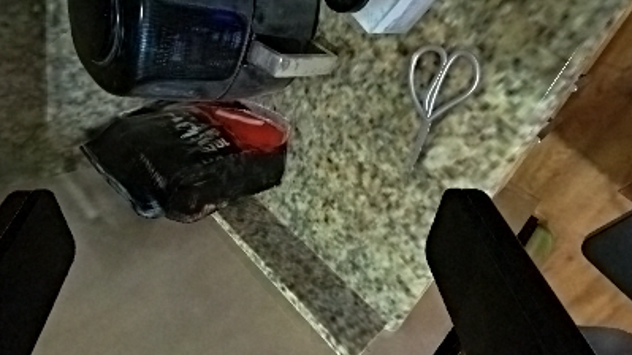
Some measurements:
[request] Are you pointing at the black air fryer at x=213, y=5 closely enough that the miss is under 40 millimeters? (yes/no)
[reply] no
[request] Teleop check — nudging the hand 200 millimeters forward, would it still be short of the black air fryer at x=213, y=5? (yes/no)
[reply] yes
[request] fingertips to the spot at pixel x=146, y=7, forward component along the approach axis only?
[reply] 369 millimeters
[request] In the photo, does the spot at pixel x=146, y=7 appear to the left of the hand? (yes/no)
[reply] yes
